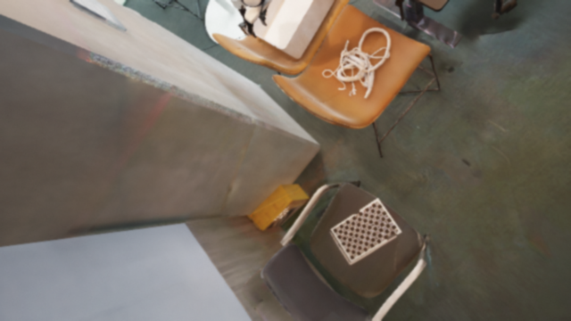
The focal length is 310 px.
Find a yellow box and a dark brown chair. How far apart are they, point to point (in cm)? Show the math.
Yellow box: pixel (282, 210), depth: about 197.4 cm
Dark brown chair: pixel (398, 251), depth: about 149.5 cm
Difference in the image plane: about 57.5 cm
Depth difference = 197.4 - 149.5 = 47.9 cm
Distance = sqrt(difference in the image plane^2 + depth difference^2) = sqrt(57.5^2 + 47.9^2) = 74.8 cm
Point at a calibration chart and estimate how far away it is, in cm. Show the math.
Location: (362, 227)
Opposite edges: (341, 246), (389, 214)
Apparent size = sqrt((389 - 341)^2 + (246 - 214)^2) = 58 px
Actual size: about 29.5 cm
Distance from the camera = focal length * actual size / apparent size = 310 * 29.5 / 58 = 157.7 cm
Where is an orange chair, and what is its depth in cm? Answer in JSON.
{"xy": [248, 53], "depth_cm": 136.3}
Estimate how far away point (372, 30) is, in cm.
137.3
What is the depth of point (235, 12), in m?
2.612
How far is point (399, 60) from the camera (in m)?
1.318
